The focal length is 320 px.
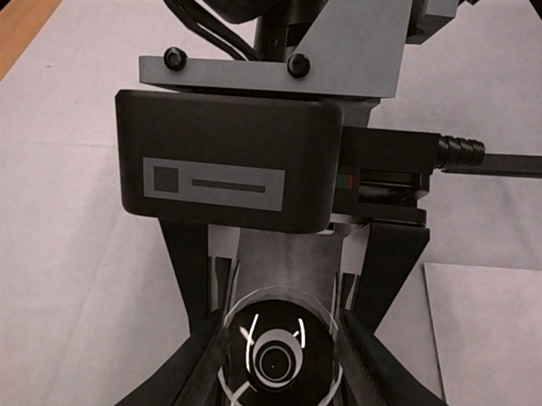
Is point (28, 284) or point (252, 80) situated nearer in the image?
point (252, 80)

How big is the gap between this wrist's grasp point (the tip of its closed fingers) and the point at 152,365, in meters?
0.10

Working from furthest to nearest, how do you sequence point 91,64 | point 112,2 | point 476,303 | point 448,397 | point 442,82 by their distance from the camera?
point 112,2 > point 91,64 > point 442,82 > point 476,303 > point 448,397

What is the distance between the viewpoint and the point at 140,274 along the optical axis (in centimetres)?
18.6

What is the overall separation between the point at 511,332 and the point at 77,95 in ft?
1.13

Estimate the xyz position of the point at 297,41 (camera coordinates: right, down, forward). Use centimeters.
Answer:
(1.2, -7.4, 14.6)

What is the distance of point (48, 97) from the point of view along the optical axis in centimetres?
26.7

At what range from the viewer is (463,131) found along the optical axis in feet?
0.78

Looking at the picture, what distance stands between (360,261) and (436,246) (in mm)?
100

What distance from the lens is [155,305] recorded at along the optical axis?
176 mm

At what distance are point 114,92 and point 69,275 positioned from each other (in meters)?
0.16

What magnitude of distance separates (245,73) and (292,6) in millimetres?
99

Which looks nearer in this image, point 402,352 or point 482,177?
point 402,352

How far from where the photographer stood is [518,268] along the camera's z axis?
18.3 centimetres

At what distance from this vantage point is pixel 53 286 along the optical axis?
0.601ft

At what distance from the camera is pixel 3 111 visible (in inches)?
10.21

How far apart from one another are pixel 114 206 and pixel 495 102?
0.30 meters

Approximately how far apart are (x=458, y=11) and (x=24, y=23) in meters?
0.47

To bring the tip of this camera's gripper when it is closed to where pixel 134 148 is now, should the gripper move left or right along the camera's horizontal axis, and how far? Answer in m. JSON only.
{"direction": "left", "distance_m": 0.027}

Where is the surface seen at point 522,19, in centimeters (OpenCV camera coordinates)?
(24.6, -17.9, 31.0)

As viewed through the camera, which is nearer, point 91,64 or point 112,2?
point 91,64

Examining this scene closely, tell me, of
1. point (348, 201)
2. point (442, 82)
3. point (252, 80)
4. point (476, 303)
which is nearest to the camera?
point (252, 80)

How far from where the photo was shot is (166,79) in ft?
0.21

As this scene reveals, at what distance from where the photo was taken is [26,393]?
0.16 meters

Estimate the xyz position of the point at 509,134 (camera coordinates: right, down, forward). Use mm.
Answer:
(177, -51, 235)

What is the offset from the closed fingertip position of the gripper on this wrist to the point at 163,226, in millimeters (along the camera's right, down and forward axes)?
(-43, -28, 25)

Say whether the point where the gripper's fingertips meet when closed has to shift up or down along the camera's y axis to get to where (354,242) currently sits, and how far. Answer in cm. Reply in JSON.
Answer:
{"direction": "up", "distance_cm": 2.0}
